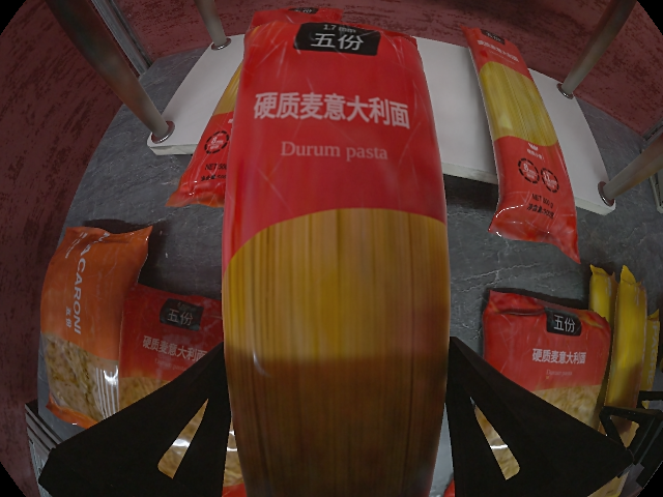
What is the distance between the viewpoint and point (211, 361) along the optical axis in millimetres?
79

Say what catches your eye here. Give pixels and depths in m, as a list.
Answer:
- yellow spaghetti bag (631,303): 0.145 m
- orange pasta bag (97,259): 0.202 m
- red spaghetti bag (326,375): 0.072 m

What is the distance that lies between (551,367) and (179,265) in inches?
14.09

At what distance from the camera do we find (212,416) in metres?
0.08

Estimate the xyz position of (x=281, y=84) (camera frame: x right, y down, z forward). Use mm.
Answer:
(-17, -56, 79)

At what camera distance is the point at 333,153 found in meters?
0.08

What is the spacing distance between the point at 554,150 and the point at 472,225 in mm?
110

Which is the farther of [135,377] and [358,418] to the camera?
[135,377]

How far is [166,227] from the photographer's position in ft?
0.85

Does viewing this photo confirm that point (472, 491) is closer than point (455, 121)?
Yes

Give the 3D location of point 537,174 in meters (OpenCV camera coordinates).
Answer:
(0.146, -0.053, 0.150)

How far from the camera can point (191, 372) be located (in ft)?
0.24

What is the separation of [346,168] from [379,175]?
10 mm

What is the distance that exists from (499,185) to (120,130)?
0.51 m

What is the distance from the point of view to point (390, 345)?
0.243 feet

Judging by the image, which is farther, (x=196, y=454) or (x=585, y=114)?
(x=585, y=114)

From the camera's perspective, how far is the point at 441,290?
81 mm

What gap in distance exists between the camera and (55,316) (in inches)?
7.19
